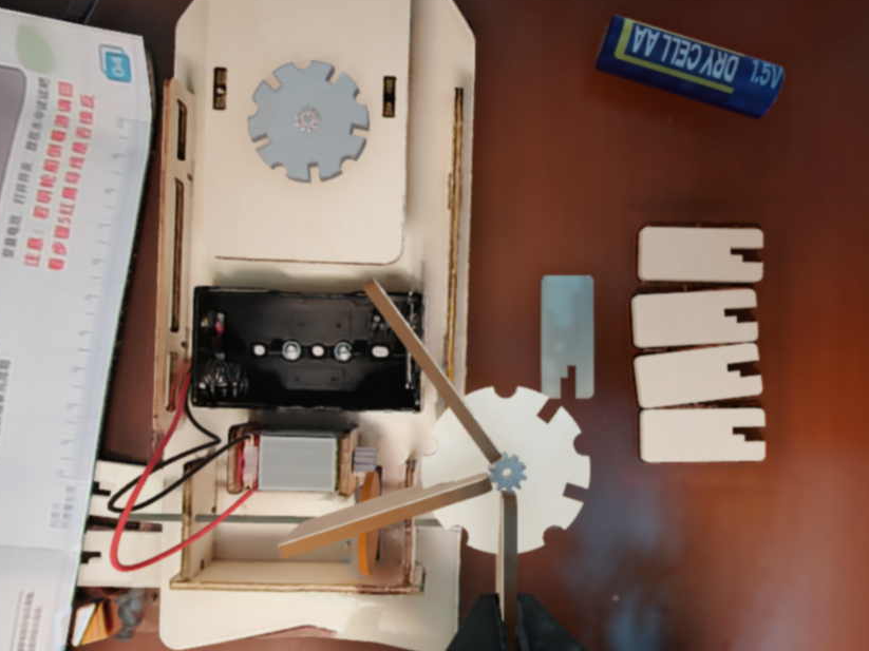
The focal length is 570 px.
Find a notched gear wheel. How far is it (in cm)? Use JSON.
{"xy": [293, 113], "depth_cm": 13.5}
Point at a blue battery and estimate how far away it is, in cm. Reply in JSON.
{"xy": [685, 68], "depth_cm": 15.3}
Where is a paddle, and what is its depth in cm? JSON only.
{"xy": [699, 380], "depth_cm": 16.2}
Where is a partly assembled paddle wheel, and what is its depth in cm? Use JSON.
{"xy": [489, 473], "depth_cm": 9.6}
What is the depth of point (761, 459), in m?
0.162
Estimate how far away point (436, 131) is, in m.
0.160
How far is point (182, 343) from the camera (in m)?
0.156
